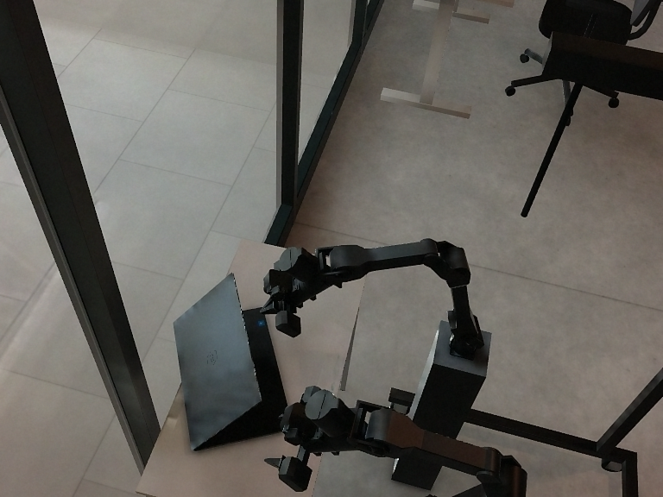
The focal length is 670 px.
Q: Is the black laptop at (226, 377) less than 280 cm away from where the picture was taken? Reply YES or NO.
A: YES
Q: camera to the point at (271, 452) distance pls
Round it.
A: The z-distance from the camera to the point at (271, 452) is 163 cm.
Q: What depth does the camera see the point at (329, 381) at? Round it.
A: The point at (329, 381) sits 177 cm from the camera.
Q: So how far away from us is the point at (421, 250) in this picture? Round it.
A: The point at (421, 250) is at a depth of 143 cm.
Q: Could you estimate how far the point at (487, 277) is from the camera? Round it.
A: The camera is separated from the point at (487, 277) by 297 cm.
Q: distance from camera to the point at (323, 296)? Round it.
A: The point at (323, 296) has a depth from the camera of 194 cm.
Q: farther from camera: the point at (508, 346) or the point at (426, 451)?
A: Comparing the point at (508, 346) with the point at (426, 451), the object at greater depth is the point at (508, 346).
